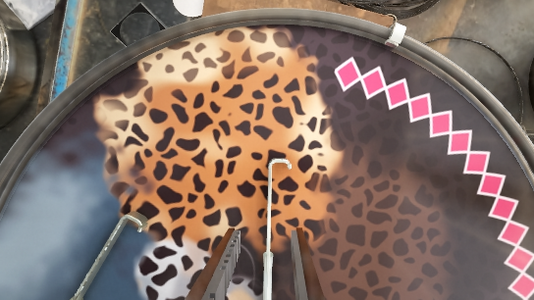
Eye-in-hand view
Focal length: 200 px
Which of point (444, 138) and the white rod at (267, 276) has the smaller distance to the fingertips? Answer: In the comparison of point (444, 138) and the white rod at (267, 276), the gripper's nearest is the white rod at (267, 276).
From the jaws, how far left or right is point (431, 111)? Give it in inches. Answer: For the fingers to line up with point (431, 111), the hand should shift 5 in right.
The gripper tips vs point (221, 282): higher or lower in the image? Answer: In the image, the gripper tips appear higher than point (221, 282).
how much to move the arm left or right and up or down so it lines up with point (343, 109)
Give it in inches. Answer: In the wrist camera view, aligning the jaws with point (343, 109) takes a move of 2 in right and 3 in up.
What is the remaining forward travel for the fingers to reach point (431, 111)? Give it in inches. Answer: Only counting the approach direction, point (431, 111) is forward of the fingertip plane by 1 in.
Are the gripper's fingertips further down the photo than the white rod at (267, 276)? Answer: No.
